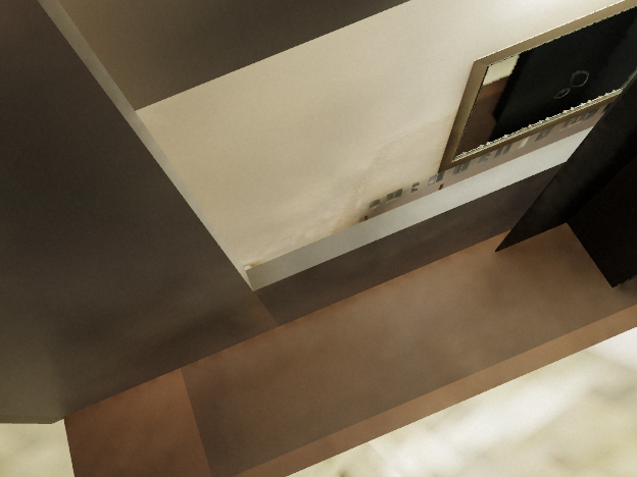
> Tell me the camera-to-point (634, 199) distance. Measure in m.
2.21 m
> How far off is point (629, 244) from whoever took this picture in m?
2.35 m
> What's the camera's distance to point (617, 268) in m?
2.51 m
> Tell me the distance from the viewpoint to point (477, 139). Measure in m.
1.78 m
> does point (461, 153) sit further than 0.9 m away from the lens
yes
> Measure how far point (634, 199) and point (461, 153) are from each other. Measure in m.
0.96 m
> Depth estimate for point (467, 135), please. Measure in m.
1.72 m
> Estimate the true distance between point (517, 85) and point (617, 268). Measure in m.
1.47 m
